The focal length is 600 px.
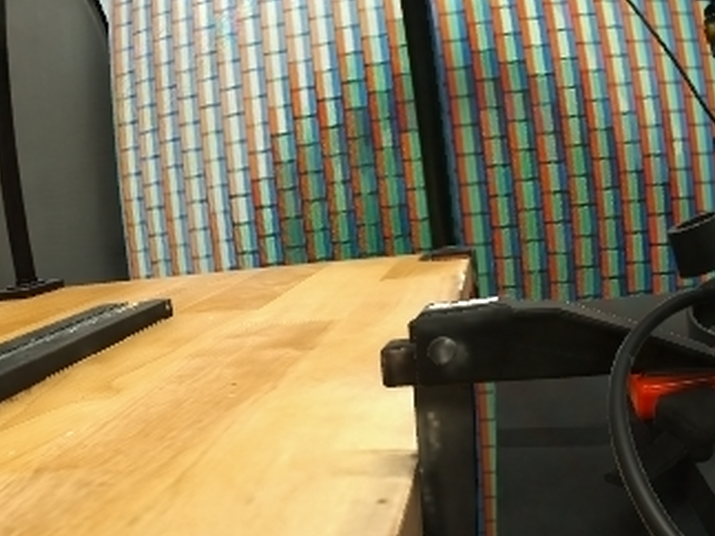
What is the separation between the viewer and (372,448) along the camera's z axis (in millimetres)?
190

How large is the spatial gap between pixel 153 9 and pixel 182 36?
0.269ft

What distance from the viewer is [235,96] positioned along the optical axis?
91.7 centimetres

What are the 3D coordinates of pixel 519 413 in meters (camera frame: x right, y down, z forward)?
(0.051, 0.046, 0.183)

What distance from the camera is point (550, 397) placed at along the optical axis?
19.2 centimetres

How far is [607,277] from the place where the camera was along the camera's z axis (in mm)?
838

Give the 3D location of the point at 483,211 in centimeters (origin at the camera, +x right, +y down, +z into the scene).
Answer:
(18.4, -8.2, 86.4)

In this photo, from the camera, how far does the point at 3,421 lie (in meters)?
0.243

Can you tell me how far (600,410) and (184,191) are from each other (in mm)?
871

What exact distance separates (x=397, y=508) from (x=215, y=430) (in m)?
0.093

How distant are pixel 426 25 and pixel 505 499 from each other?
20.50 inches

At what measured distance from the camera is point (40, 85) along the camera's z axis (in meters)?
0.925

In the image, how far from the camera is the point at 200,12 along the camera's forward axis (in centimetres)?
91.4

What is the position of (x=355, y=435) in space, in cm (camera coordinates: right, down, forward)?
(-0.1, 5.8, 20.2)

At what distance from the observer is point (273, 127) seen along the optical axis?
911 millimetres

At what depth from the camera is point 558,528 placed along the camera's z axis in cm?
11.7

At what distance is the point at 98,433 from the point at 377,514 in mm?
134
